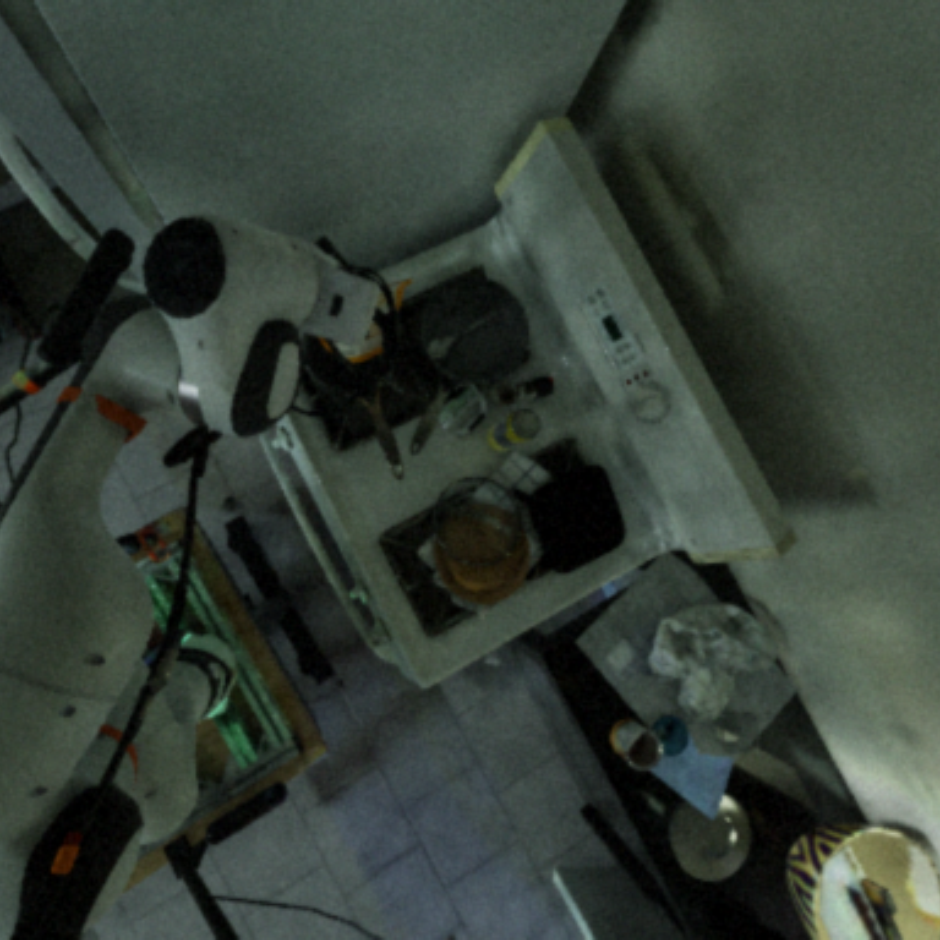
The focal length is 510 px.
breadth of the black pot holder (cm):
17
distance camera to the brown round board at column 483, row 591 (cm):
93
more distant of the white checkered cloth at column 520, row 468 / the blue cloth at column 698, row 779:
blue cloth
